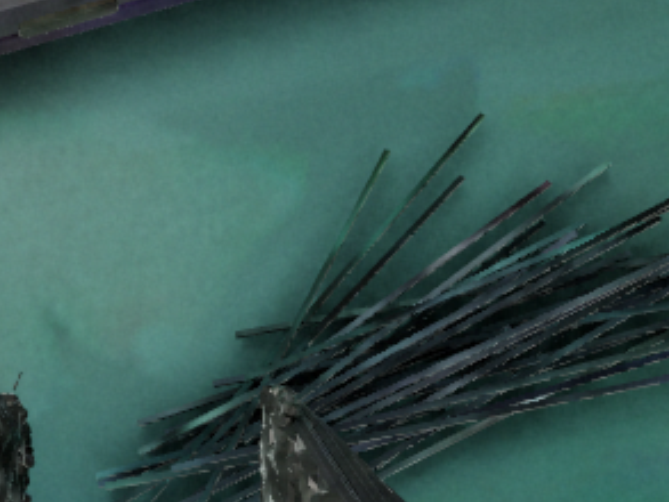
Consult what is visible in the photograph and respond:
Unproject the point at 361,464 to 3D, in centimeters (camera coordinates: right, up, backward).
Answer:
(0.2, -2.0, -8.0)

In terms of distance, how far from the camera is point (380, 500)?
0.074 m

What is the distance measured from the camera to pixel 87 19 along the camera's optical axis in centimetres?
15.9

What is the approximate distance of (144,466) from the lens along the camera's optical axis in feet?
0.515

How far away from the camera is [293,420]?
8.8cm

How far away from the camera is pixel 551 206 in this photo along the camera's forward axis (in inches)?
7.37

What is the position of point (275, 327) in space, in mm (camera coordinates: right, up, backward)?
(-13, -16, -170)

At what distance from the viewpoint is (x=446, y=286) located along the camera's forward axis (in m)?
0.177

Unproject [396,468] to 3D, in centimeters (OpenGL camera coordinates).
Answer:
(1.0, -4.2, -17.0)

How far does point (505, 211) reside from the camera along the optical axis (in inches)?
7.29

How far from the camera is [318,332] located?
0.169m

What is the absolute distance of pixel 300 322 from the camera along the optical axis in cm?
16.8
